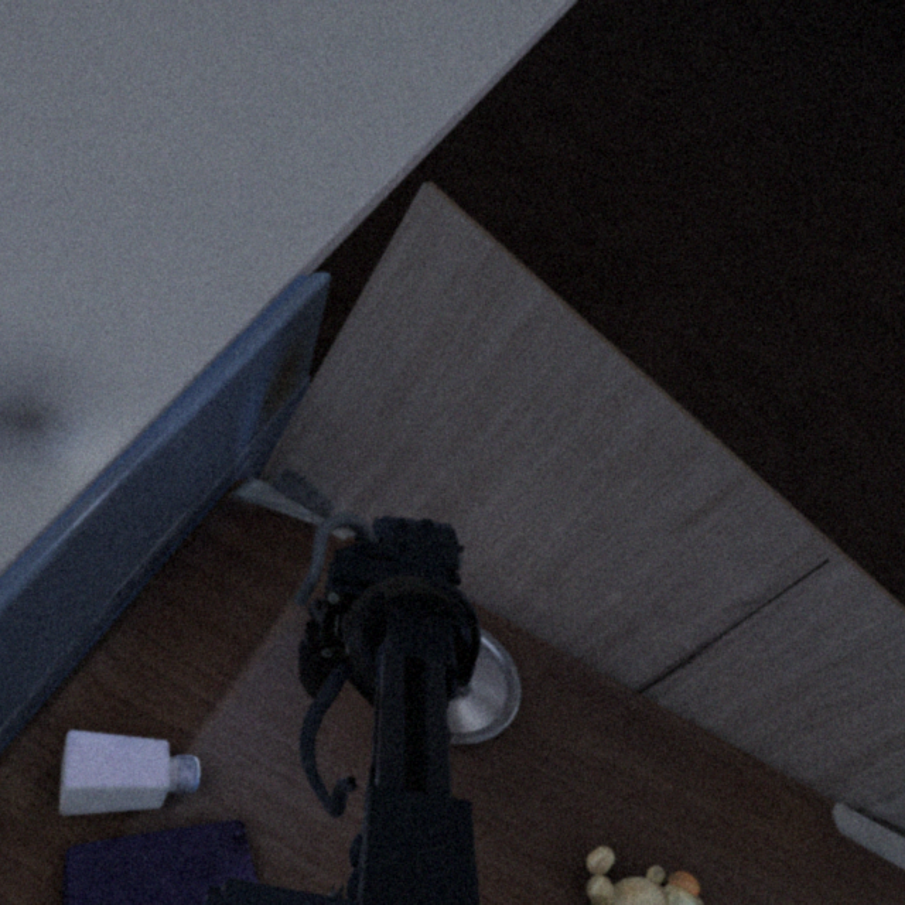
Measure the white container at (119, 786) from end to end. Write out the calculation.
Real size ≈ 7.6 cm
Edges: (60, 772), (199, 772)
Size in pixels = 199 − 60 = 139 px
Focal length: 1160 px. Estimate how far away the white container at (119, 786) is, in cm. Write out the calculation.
Depth = focal length × real size ÷ size in pixels = 1160 × 7.6 ÷ 139 = 63.4 cm
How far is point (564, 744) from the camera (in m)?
0.758
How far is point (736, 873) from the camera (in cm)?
72.3
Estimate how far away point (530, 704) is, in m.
0.773
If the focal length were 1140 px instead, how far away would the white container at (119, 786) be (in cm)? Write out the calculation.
Depth = focal length × real size ÷ size in pixels = 1140 × 7.6 ÷ 139 = 62.3 cm
